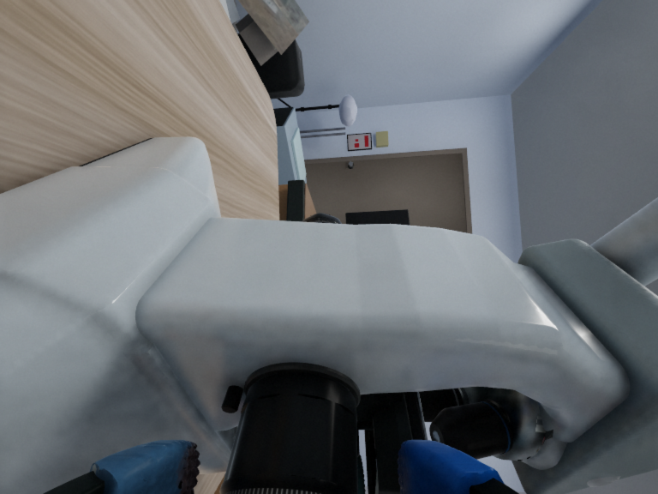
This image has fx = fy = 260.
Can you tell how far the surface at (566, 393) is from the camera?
Around 98 mm.
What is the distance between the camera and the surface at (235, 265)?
Around 106 mm.
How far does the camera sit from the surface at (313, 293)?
Around 94 mm.
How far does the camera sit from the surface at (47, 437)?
Around 73 mm.
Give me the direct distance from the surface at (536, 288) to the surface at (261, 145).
Around 453 mm.
